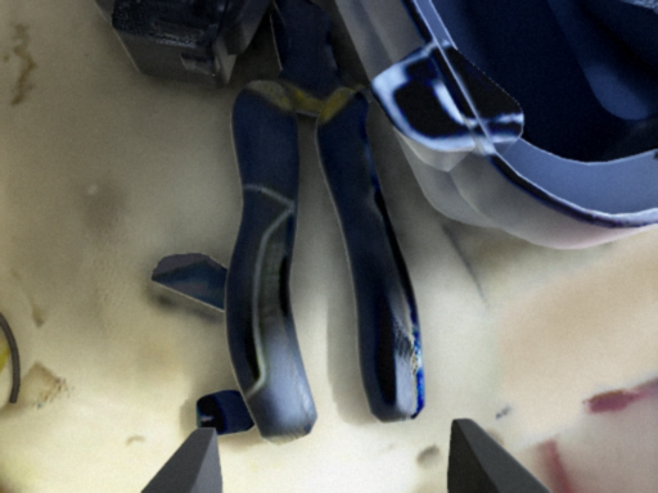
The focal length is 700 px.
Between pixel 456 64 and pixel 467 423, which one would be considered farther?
pixel 456 64

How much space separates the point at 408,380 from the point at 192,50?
0.130 metres

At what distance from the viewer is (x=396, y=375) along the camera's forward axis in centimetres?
22.6

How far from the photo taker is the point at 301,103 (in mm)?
248

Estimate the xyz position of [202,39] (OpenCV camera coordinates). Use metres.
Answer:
(-0.041, -0.068, 0.230)

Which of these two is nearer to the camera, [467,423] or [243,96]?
[467,423]

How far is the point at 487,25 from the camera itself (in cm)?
25.3

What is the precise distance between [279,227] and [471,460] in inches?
5.75

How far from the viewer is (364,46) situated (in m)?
0.243

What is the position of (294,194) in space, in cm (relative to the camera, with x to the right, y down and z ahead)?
(-1.1, -1.7, 23.5)

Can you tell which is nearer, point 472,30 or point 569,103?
point 569,103

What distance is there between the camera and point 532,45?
22.6 cm

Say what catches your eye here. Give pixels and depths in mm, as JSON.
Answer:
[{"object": "dark grey cable", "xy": [12, 339], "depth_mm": 242}]

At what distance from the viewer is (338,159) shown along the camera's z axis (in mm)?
241

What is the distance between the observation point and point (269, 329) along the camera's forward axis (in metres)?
0.220

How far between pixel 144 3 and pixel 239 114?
48 mm

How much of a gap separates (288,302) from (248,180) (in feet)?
0.141

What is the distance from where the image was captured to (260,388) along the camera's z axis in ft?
0.712
